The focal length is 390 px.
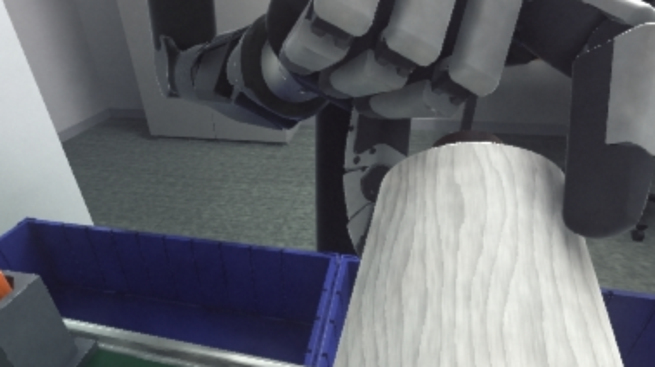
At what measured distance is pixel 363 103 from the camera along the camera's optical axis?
163 mm

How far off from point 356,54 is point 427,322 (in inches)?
3.38

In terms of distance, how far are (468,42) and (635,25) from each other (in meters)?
0.036

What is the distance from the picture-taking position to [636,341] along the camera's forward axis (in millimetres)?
455

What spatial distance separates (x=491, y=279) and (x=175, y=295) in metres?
0.564

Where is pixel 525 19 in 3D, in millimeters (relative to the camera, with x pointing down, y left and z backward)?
(-50, -60, -132)

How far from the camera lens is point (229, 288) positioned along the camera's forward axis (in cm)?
53.3

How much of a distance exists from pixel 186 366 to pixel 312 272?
9.49 inches

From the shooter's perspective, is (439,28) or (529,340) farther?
(439,28)

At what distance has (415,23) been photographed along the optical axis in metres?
0.111

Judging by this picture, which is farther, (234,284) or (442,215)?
(234,284)

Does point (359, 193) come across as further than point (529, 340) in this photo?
Yes

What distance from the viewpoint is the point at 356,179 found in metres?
0.176

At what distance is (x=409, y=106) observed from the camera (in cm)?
13.5

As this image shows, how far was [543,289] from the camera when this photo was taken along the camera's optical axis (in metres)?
0.086

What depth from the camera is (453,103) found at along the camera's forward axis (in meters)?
0.133

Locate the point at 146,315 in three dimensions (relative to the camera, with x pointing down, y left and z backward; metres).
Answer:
(0.199, 0.274, -0.541)

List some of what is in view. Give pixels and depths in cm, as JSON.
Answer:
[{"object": "pirn block", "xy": [25, 345], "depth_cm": 22.1}]
